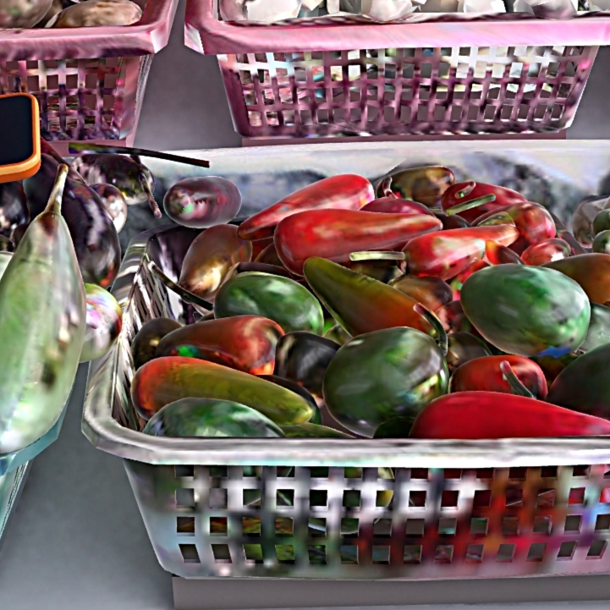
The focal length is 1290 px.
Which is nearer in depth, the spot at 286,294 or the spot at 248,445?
spot at 248,445

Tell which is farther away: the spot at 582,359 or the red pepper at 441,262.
red pepper at 441,262

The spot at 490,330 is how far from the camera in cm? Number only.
65

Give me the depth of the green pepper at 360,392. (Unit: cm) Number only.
61

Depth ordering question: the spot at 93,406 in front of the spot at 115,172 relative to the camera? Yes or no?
yes

